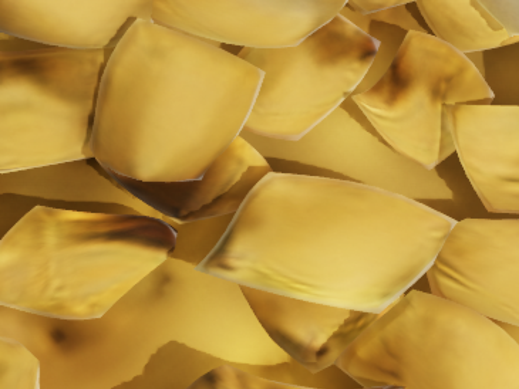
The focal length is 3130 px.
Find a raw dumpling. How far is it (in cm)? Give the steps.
Pixel: (296, 240)
Edge pixels: (233, 217), (430, 266)
Apparent size = sqrt((430 - 233)^2 + (266 - 217)^2) = 203 px
Physical size: about 3.4 cm
Distance from the camera = focal length * physical size / apparent size = 3130 * 3.4 / 203 = 52.4 cm
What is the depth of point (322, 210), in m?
0.516
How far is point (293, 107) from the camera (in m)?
0.533
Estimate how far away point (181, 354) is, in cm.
53.2
